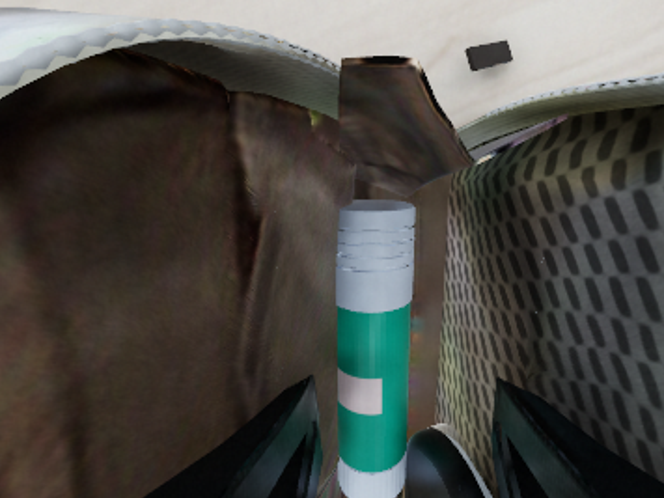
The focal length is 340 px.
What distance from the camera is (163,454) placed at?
0.223ft

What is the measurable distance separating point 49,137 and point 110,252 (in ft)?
0.05

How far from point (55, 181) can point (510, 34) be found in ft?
0.38

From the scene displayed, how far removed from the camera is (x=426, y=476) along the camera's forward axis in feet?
0.35

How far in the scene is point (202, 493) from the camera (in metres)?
0.05

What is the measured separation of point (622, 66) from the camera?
91 millimetres

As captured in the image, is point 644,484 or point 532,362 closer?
point 644,484

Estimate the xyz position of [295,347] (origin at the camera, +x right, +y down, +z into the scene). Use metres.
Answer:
(-0.006, 0.025, 0.089)

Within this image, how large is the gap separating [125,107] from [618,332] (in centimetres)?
8.3

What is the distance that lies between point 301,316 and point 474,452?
0.212 ft

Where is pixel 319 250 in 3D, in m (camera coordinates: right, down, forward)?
(0.000, 0.001, 0.087)

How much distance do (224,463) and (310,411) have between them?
3.0 centimetres

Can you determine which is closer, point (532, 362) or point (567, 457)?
point (567, 457)

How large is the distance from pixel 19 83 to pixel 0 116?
14mm

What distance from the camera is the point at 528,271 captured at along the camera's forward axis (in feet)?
0.23

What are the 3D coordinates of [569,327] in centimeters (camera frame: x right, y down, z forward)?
(4.9, 1.6, 6.2)

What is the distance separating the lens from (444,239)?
106 mm

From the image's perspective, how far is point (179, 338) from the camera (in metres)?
0.07

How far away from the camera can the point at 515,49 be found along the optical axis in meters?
0.10

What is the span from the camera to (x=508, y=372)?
0.08 meters
